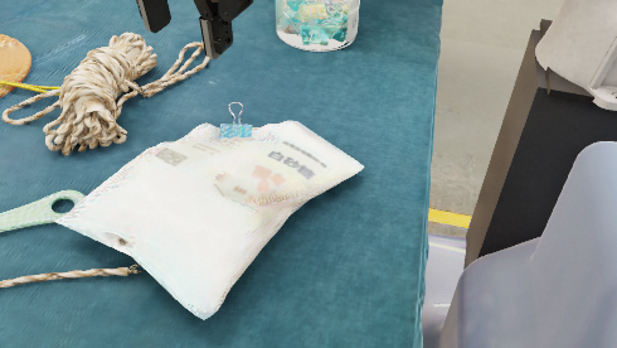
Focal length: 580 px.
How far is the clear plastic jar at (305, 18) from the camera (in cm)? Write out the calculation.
Actual span ≈ 9.2 cm
Edges: (276, 16), (357, 24)
Span in the image = sqrt((357 - 276)^2 + (24 - 16)^2) = 81 px
Depth = focal length * actual span / span in the image = 580 * 9.2 / 81 = 65.9 cm
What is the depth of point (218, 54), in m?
0.441
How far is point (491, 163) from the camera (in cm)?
87.2
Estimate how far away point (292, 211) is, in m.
0.449
